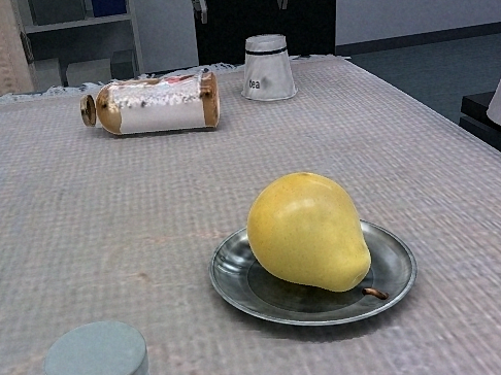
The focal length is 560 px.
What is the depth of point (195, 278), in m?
0.407
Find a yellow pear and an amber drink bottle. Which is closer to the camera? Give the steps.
Yellow pear: pixel (293, 232), depth ≈ 34.5 cm
Amber drink bottle: pixel (155, 96), depth ≈ 65.5 cm
Comparison: 34.5 < 65.5
Answer: yellow pear
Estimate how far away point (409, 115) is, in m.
0.649
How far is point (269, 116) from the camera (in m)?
0.698
